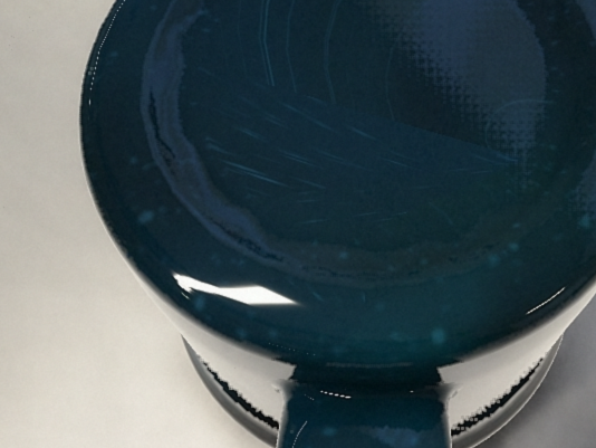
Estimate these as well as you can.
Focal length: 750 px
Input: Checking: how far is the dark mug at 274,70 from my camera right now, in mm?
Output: approximately 121 millimeters
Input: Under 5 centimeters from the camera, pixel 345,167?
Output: no
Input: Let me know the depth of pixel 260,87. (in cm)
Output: approximately 12.0 centimeters
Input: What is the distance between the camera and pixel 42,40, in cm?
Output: approximately 24.1 centimeters
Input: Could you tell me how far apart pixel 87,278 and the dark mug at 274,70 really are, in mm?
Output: approximately 108 millimeters
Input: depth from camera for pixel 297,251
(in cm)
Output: approximately 10.8 centimeters
